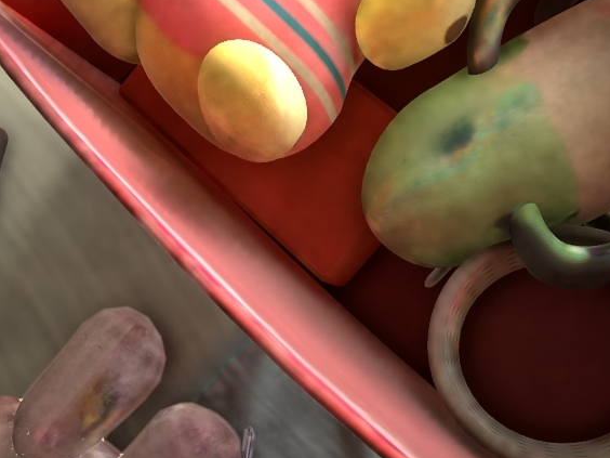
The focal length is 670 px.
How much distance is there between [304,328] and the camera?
20.0 cm

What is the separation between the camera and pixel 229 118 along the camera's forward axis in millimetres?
196

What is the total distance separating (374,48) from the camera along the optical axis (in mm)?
215

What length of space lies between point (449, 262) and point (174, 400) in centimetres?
15.2

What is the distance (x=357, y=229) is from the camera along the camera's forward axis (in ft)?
0.858

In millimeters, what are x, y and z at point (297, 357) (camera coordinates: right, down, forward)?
(-2, 33, 170)

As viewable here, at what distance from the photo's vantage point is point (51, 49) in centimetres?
26.7

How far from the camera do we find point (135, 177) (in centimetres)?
20.8

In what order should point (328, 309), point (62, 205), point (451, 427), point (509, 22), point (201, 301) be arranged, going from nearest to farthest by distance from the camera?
1. point (451, 427)
2. point (328, 309)
3. point (509, 22)
4. point (201, 301)
5. point (62, 205)

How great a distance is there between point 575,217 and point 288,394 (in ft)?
0.475

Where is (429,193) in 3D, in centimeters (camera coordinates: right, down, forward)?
(3.9, -1.1, 21.1)

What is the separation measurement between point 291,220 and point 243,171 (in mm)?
30

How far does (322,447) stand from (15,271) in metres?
0.182

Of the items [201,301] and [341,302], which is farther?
[201,301]

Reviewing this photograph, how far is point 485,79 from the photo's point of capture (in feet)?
0.701

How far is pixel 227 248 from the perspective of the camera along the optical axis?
218 millimetres

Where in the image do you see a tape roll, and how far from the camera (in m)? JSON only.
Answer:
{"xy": [575, 457], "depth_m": 0.205}

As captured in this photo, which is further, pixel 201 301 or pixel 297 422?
pixel 201 301
